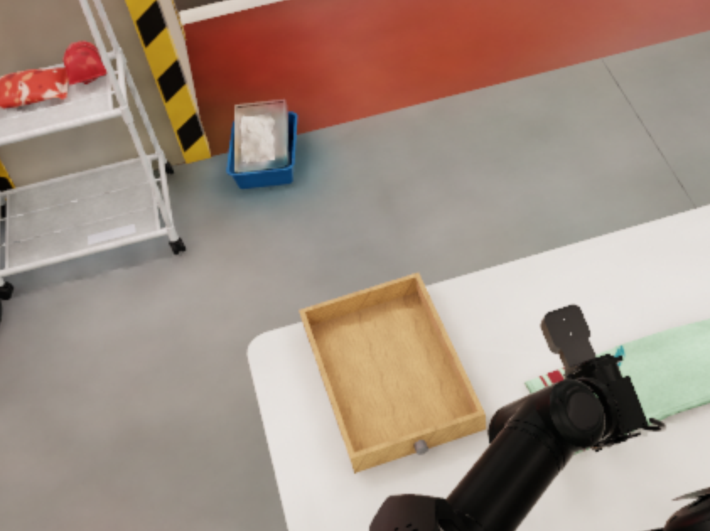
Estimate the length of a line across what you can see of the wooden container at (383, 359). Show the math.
True span ~ 20.0 cm
Opposite edges: (327, 393), (455, 349)
Span in pixels = sqrt((455 - 327)**2 + (393 - 349)**2) = 135 px
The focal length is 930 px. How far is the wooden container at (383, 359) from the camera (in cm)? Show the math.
Depth = focal length * true span / span in pixels = 930 * 20.0 / 135 = 137.8 cm
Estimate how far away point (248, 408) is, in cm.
242.4
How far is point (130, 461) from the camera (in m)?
2.367
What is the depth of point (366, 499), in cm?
129.8
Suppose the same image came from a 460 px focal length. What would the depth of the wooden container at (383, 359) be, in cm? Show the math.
Depth = focal length * true span / span in pixels = 460 * 20.0 / 135 = 68.1 cm
